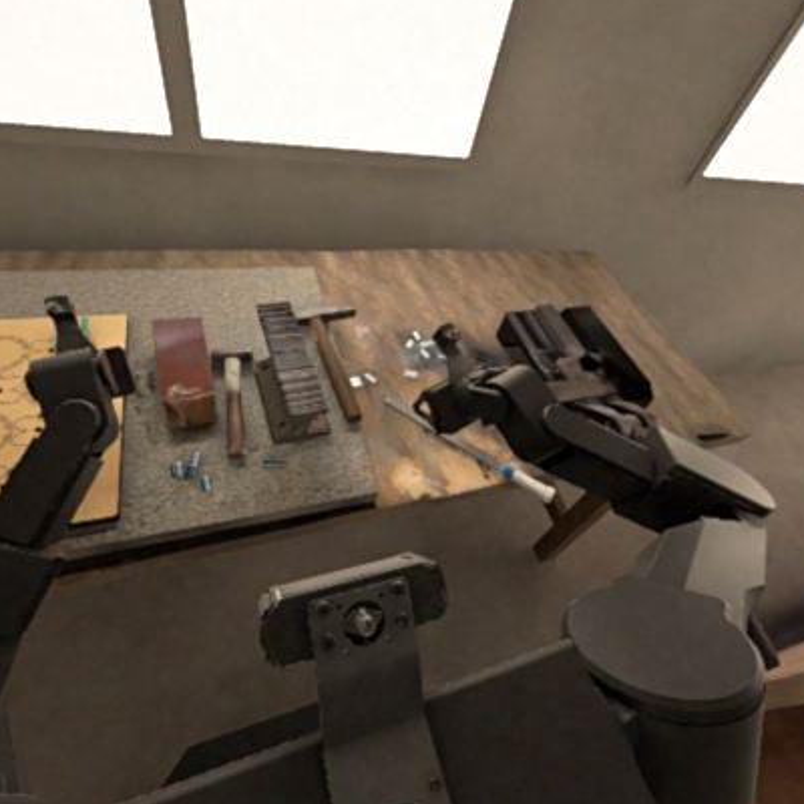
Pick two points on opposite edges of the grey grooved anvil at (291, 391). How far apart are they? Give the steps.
Real size ~ 24.6 cm
Edge pixels: (267, 303), (304, 439)
Size in pixels = sqrt((304 - 267)**2 + (439 - 303)**2) = 141 px
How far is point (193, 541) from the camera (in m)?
0.684
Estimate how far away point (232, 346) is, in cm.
89.5
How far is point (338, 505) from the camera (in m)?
0.758
